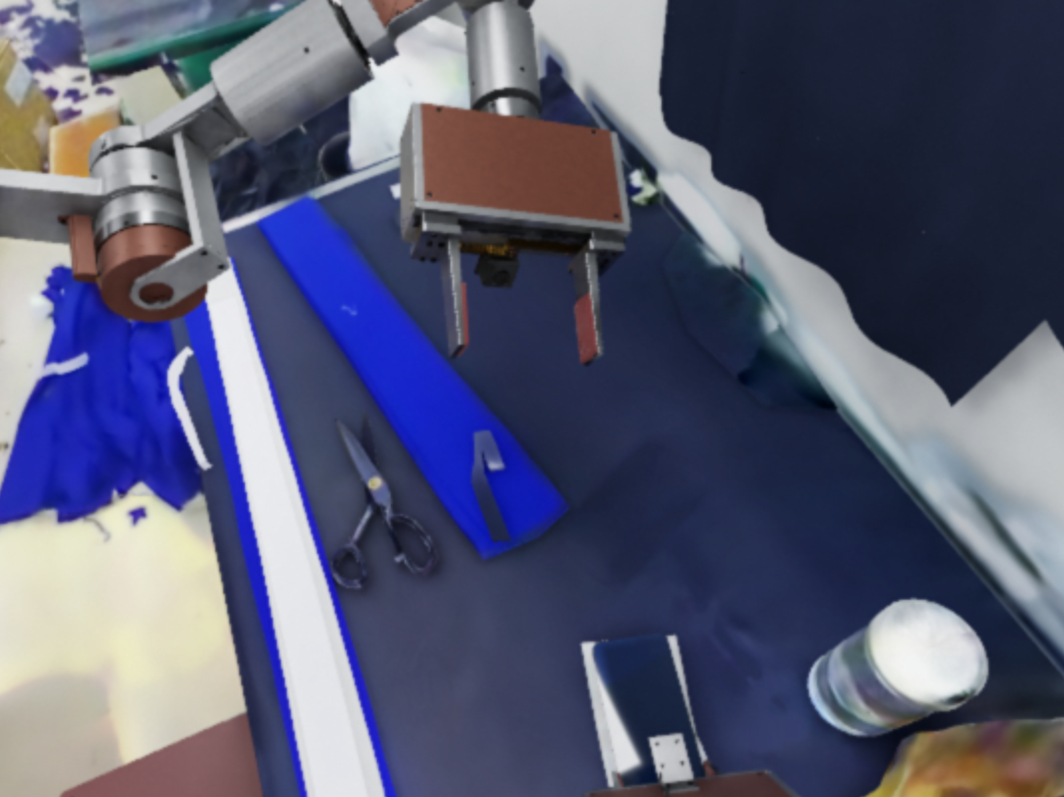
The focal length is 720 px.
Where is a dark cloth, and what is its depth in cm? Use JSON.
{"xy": [736, 323], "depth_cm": 92.6}
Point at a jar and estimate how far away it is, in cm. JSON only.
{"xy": [873, 710], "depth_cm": 60.8}
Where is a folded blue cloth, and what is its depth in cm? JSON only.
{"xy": [331, 283], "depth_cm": 110.5}
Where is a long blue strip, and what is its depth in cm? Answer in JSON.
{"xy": [202, 323], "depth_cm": 111.4}
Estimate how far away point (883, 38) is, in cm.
58.4
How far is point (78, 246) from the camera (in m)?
0.516
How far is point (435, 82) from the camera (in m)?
1.181
